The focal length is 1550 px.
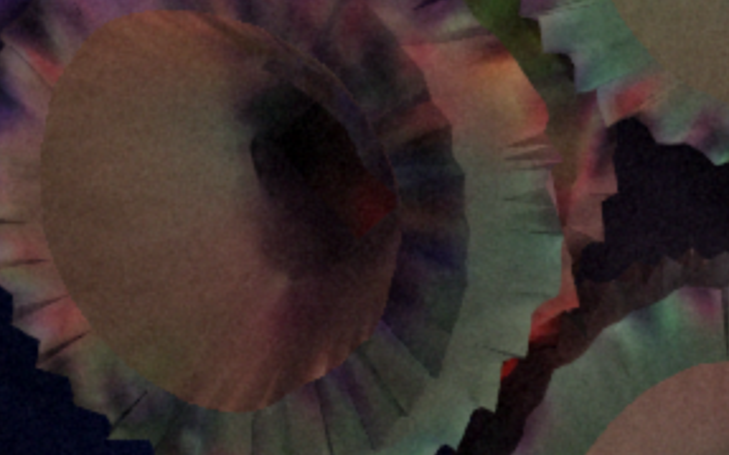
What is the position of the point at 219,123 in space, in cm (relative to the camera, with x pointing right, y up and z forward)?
(-1.6, 1.2, 17.3)

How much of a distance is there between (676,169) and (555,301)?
0.059m

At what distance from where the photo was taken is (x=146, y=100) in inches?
6.56

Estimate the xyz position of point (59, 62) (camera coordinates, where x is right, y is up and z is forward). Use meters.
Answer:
(-0.032, 0.017, 0.160)

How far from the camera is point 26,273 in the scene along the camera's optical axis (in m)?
0.172

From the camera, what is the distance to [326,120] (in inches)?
7.85

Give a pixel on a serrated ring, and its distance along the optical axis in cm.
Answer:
(100, 242), 17.2 cm

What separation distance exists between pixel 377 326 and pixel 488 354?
12 millimetres

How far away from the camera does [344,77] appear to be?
146 mm

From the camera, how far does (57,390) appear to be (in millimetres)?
211

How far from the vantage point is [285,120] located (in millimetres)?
183

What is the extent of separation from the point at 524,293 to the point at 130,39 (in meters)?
0.048

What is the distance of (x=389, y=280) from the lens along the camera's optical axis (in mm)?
156

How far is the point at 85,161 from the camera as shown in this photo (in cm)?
16.8
